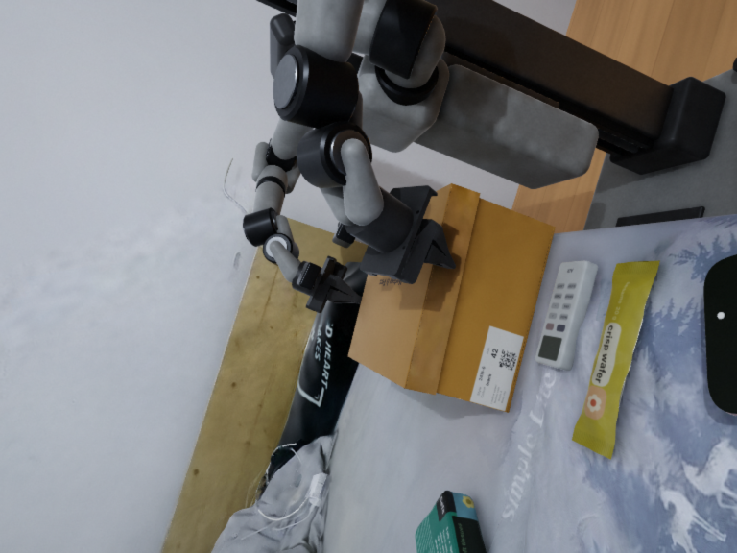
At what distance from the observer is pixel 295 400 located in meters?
1.608

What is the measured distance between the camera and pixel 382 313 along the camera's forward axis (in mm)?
685

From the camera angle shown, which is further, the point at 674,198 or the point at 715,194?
the point at 674,198

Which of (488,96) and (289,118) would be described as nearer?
(289,118)

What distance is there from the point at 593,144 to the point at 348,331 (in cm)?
84.1

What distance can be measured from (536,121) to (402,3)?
11.53 inches

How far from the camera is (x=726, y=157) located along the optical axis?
779 mm

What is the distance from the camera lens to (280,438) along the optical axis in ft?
5.407

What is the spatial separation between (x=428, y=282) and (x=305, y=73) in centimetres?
27.2

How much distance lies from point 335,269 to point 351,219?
425mm

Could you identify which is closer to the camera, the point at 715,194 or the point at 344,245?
the point at 344,245

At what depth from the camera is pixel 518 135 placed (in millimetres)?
731

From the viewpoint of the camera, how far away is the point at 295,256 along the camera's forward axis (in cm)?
86.8

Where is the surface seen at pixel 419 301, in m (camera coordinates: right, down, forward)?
(0.062, 0.031, 0.557)

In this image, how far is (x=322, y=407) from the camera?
1438mm

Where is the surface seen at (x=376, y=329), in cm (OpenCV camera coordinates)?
(1.2, 8.0, 69.1)

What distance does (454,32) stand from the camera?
73.9 centimetres
